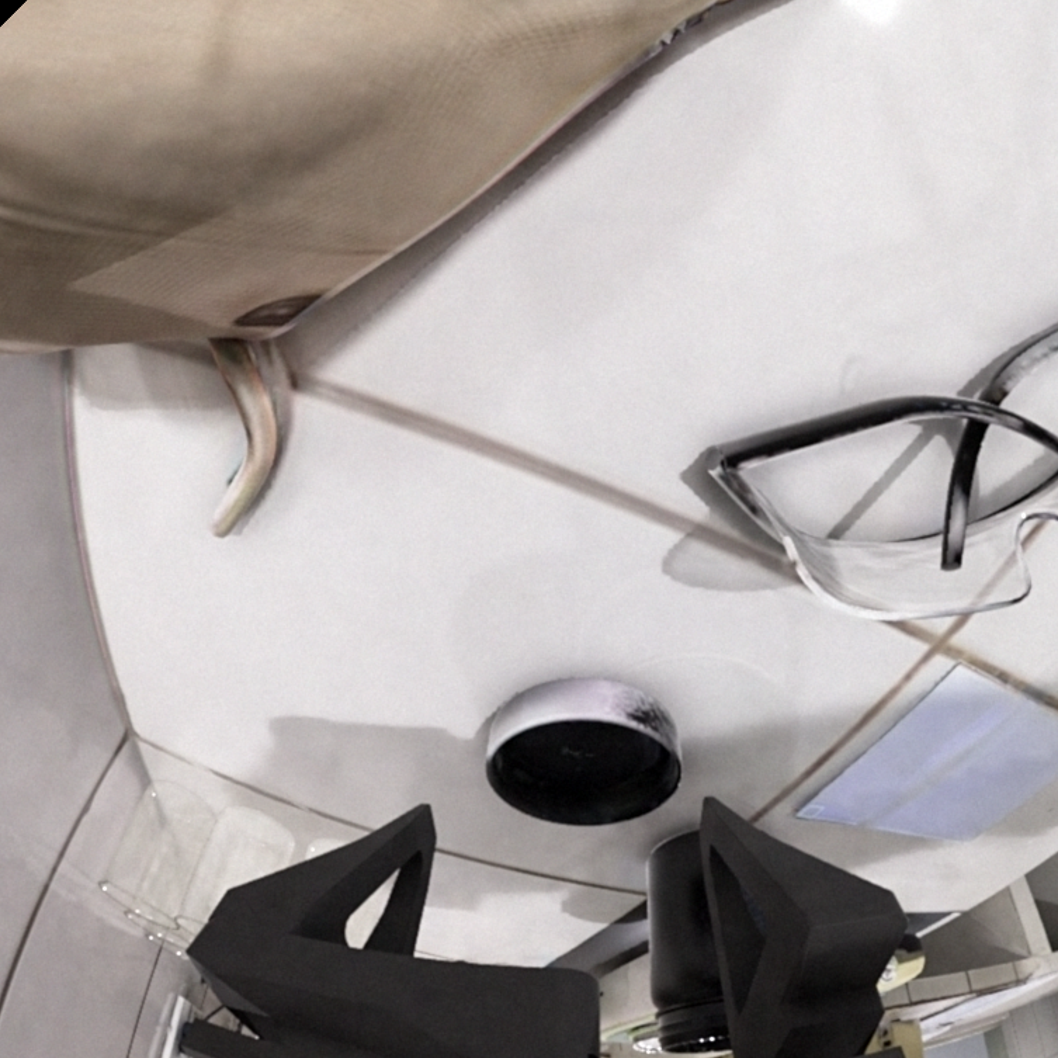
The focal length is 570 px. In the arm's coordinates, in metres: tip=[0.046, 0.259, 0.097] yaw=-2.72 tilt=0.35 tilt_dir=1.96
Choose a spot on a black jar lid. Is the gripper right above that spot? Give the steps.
Black jar lid: at (582, 722)
Spot straight below the gripper: (570, 724)
Error right in the image ≈ 0.004 m
Error up in the image ≈ 0.001 m
Image right, in the arm's axes = (cos(yaw), sin(yaw)) = (cos(-2.72), sin(-2.72)) = (-0.912, -0.409)
Image up, in the arm's axes = (-sin(yaw), cos(yaw)) = (0.409, -0.912)
Move = error right × image right + error up × image up = 0.004 × (-0.912, -0.409) + 0.001 × (0.409, -0.912) = (-0.003, -0.003) m
New position = tip + move = (0.046, 0.259) + (-0.003, -0.003) = (0.043, 0.256) m
Length of the move = √((-0.003)² + (-0.003)²) = 0.004 m
Lined up (within 0.02 m)? 0.004 < 0.02, so yes
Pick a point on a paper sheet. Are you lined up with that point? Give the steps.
Paper sheet: at (982, 748)
Spot straight below the gripper: (570, 724)
Error right in the image ≈ 0.176 m
Error up in the image ≈ -0.030 m
Image right, in the arm's axes = (cos(yaw), sin(yaw)) = (cos(-2.72), sin(-2.72)) = (-0.912, -0.409)
Image up, in the arm's axes = (-sin(yaw), cos(yaw)) = (0.409, -0.912)
Move = error right × image right + error up × image up = 0.176 × (-0.912, -0.409) + (-0.030) × (0.409, -0.912) = (-0.173, -0.045) m
New position = tip + move = (0.046, 0.259) + (-0.173, -0.045) = (-0.127, 0.214) m
Length of the move = √((-0.173)² + (-0.045)²) = 0.179 m
Lined up (within 0.02 m)? 0.179 ≥ 0.02, so no
